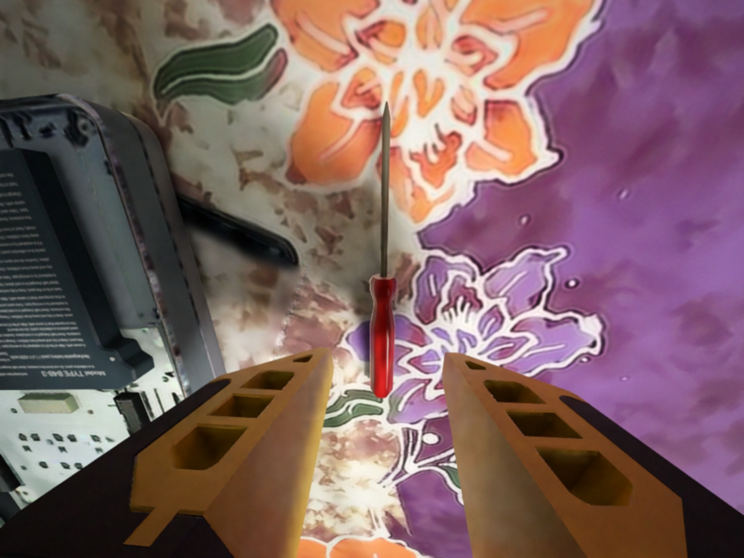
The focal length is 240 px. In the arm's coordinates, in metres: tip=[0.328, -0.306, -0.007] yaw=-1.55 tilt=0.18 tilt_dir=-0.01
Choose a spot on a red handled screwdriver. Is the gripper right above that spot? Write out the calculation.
Red handled screwdriver: at (383, 373)
Going straight down, the gripper lands at: (385, 345)
Offset right in the picture ≈ -0.001 m
Offset up in the picture ≈ -0.014 m
Picture right, in the arm's axes = (cos(yaw), sin(yaw)) = (cos(-1.55), sin(-1.55)) = (0.021, -1.000)
Picture up, in the arm's axes = (-sin(yaw), cos(yaw)) = (1.000, 0.021)
Move = offset right · picture right + offset up · picture up = -0.001 · (0.021, -1.000) + (-0.014) · (1.000, 0.021) = (-0.014, 0.001) m
New position = tip + move = (0.328, -0.306) + (-0.014, 0.001) = (0.314, -0.305) m
Length of the move = √((-0.014)² + 0.001²) = 0.014 m
Lined up (within 0.02 m)? 0.014 < 0.02, so yes
